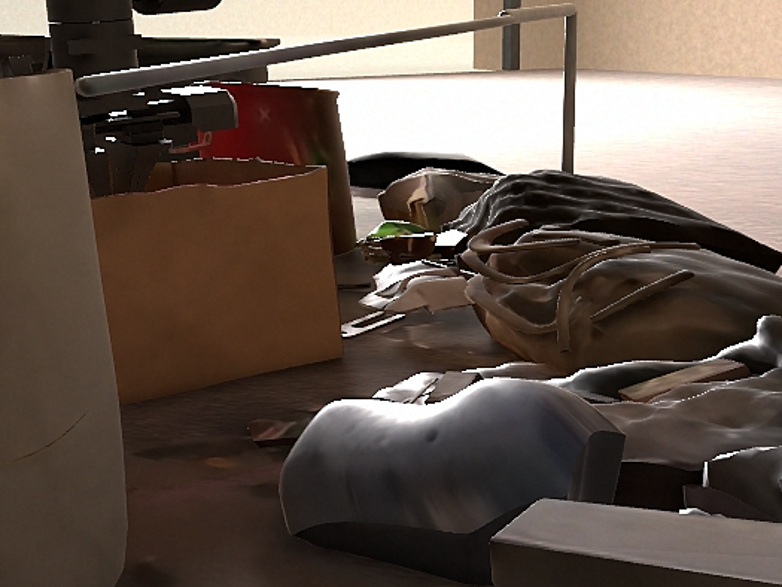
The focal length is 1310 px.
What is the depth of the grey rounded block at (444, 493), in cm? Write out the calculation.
Physical size: about 9.1 cm
Edge pixels: (425, 571), (472, 384)
Size in pixels = sqrt((472 - 425)^2 + (571 - 384)^2) = 193 px
Distance from the camera = focal length * physical size / size in pixels = 1310 * 9.1 / 193 = 61.8 cm
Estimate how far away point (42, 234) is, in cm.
47.7
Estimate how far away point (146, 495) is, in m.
0.698
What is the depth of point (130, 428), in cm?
80.7
